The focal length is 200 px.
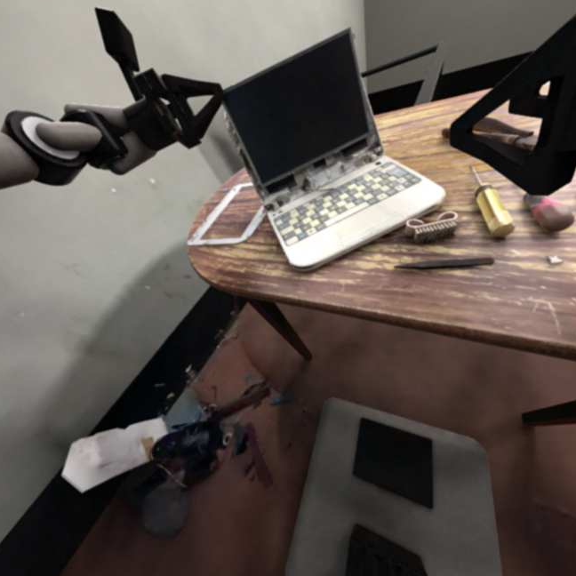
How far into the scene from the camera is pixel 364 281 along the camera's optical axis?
25.9 centimetres

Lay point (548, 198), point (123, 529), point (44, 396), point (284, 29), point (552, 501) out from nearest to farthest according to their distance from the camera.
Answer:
point (548, 198)
point (552, 501)
point (44, 396)
point (123, 529)
point (284, 29)

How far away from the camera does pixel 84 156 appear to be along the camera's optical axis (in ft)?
1.052

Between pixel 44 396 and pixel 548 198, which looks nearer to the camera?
pixel 548 198

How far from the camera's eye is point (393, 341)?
869 millimetres

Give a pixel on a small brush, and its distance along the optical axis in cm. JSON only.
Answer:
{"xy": [419, 232], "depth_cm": 25.8}

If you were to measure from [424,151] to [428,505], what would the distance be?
0.829 metres

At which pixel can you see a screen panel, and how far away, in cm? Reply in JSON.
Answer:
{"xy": [306, 87], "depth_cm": 35.2}

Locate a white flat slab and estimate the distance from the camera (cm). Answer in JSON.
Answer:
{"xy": [133, 449], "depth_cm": 83.6}

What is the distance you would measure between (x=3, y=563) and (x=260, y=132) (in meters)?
1.526

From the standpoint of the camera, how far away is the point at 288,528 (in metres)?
0.641

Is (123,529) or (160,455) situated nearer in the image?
(160,455)

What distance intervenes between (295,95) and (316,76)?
45 millimetres

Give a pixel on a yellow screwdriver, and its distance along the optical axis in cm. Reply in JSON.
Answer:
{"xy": [494, 203], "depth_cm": 23.0}

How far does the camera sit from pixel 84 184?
29.24 inches

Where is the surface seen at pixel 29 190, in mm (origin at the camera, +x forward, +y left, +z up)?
(666, 699, 263)

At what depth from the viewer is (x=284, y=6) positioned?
1226mm

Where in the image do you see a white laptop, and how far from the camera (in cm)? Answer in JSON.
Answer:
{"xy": [352, 201], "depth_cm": 34.6}

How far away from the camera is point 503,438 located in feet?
1.792

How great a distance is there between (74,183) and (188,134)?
62.0 centimetres

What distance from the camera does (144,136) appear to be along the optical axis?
0.346 metres

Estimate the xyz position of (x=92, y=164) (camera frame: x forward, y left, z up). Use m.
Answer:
(0.336, 0.272, 0.174)
